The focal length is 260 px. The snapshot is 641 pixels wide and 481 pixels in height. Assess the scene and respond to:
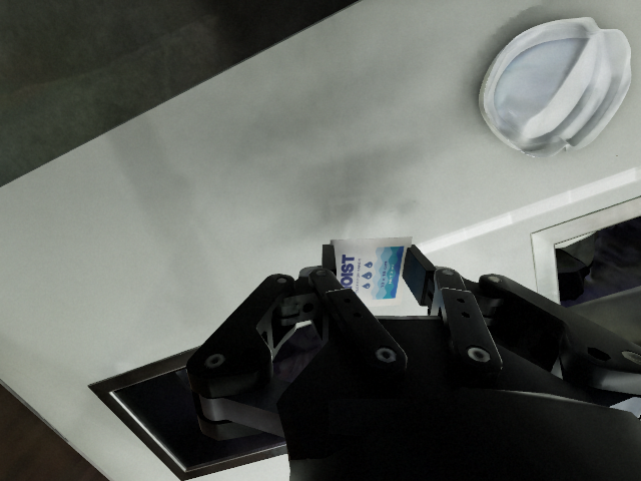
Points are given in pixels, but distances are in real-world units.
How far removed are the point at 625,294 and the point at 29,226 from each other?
0.638m

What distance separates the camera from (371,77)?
18.3 cm

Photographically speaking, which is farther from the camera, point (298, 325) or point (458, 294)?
point (298, 325)

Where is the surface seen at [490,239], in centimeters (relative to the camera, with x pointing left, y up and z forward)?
(-14.6, 0.0, 22.5)

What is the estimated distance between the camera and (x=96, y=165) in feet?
0.678

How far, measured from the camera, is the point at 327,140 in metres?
0.198

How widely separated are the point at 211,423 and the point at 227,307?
0.185 metres

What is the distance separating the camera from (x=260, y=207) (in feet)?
0.714

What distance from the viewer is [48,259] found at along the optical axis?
0.776 feet

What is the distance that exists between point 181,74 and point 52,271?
95.4cm

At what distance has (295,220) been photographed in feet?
0.726

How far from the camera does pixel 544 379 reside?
0.073 metres

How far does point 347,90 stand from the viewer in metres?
0.186

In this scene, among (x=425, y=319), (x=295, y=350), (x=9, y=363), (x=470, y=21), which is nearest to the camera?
(x=425, y=319)

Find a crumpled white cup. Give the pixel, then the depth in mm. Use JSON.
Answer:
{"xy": [538, 109], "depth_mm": 172}

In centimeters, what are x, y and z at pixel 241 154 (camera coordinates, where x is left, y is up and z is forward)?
(6.1, 6.6, 20.3)

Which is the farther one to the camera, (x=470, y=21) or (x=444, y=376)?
(x=470, y=21)

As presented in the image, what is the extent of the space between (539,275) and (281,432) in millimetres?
264
